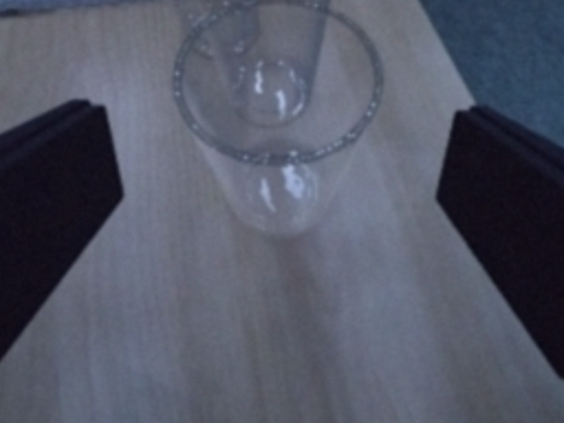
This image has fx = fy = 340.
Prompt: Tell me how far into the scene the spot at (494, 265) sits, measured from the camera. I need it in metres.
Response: 0.059

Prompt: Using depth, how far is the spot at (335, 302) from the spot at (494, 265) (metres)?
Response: 0.133

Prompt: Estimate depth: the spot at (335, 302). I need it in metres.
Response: 0.187

